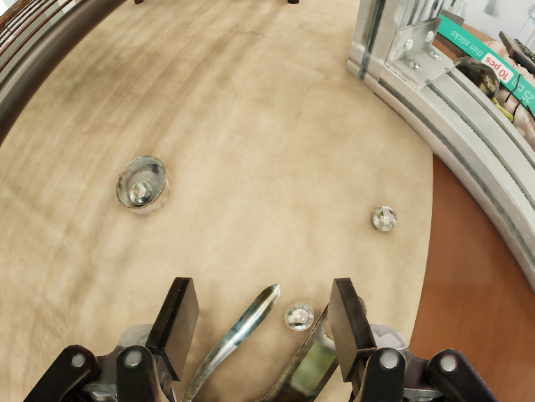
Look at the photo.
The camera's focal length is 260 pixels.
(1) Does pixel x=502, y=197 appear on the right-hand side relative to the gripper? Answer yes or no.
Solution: yes
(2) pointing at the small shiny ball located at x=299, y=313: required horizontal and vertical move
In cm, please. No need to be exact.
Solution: right: 2 centimeters; down: 4 centimeters
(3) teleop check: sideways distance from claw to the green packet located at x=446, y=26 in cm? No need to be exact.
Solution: right: 25 centimeters
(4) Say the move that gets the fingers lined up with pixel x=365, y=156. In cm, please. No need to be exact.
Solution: right: 8 centimeters; up: 4 centimeters
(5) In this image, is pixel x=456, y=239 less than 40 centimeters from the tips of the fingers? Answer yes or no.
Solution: yes
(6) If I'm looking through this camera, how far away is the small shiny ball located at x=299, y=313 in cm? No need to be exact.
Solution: around 15 centimeters
